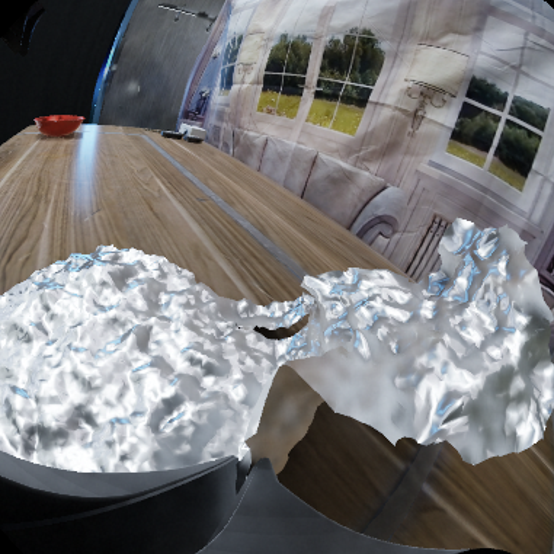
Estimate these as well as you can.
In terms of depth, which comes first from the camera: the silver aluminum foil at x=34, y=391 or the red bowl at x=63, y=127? It looks like the silver aluminum foil is nearer.
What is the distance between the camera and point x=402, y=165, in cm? 45.2 centimetres or so.
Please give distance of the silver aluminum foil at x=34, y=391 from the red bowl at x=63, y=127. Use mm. My estimate is 760 millimetres.
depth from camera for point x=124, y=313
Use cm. The camera is 14.2 centimetres from point x=124, y=313.
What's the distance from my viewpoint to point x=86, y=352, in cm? Around 11.0 centimetres.
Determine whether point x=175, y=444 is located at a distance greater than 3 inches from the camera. Yes.
